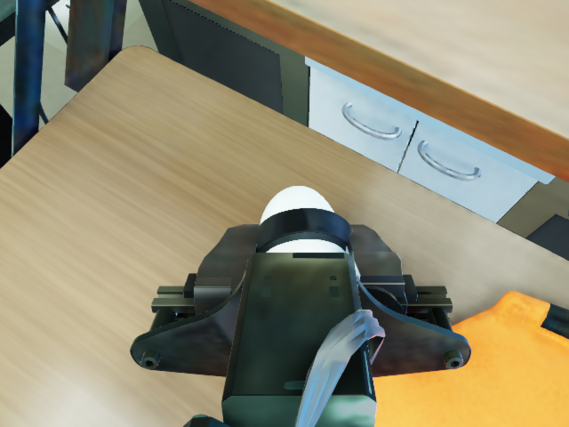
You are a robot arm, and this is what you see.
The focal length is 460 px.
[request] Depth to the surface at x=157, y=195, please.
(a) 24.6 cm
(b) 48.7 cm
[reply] a
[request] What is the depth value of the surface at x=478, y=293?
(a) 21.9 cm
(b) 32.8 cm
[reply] a
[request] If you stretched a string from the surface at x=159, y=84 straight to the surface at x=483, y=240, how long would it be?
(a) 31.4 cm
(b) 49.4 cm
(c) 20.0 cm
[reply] c
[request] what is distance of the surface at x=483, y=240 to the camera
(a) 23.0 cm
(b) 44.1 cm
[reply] a
